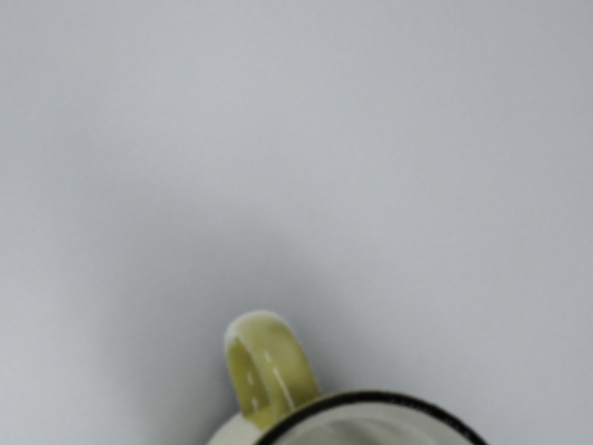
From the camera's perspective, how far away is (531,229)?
0.314 metres

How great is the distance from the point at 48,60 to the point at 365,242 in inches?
6.62

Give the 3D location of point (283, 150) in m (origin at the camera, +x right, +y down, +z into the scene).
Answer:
(-0.007, -0.034, 0.287)

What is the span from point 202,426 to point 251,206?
0.098 m

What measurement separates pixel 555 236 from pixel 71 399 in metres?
0.239

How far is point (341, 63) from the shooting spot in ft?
1.009

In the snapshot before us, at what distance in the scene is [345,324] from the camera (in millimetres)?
274

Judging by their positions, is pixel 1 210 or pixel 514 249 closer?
pixel 1 210

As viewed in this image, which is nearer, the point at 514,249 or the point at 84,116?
the point at 84,116

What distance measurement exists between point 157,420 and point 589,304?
21.1 cm

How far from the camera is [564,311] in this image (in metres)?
0.308

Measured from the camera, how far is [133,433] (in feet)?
0.775

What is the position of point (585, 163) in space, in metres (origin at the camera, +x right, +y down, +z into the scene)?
(0.144, -0.030, 0.333)

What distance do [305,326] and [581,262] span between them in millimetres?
144

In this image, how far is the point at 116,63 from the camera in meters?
0.273

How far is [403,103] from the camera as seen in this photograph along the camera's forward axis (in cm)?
31.2

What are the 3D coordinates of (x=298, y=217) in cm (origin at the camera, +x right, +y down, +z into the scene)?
(0.0, -0.2, 28.1)

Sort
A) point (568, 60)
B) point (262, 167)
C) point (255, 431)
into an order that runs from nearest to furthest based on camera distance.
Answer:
point (255, 431) → point (262, 167) → point (568, 60)

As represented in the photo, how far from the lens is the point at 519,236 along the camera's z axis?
1.021ft

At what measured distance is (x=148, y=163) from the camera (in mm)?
266

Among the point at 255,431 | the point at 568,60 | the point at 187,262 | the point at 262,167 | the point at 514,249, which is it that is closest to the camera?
the point at 255,431

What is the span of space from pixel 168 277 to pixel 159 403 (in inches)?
2.07

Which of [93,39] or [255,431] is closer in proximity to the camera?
[255,431]
